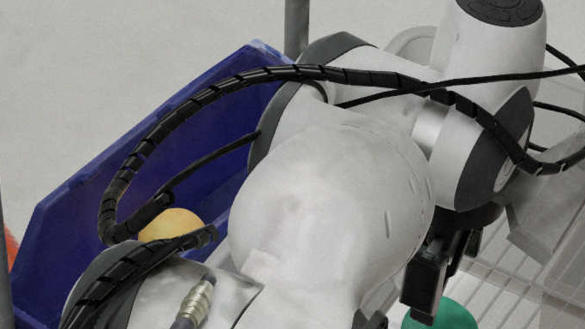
(1) The surface at (344, 189) is less than 2 m from camera, true? Reply YES or NO.
Solution: YES
(2) The surface at (552, 199) is less than 4 m from camera, true? Reply YES or NO.
Solution: YES
(3) The surface at (173, 127) is less than 2 m from camera, true? Reply YES or NO.
Solution: YES
(4) The surface at (218, 278) is less than 2 m from camera, true? Reply YES or NO.
Solution: YES
(5) The surface at (371, 125) is less than 0.9 m from camera, true? Reply YES or NO.
Solution: NO
(6) The surface at (191, 129) is less than 0.9 m from camera, true? Reply YES or NO.
Solution: NO
